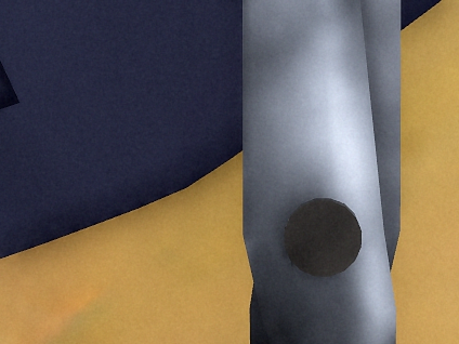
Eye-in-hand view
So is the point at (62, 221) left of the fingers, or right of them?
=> left
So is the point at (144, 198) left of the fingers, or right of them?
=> left
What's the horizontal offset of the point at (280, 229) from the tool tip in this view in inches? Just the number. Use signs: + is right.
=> -0.2
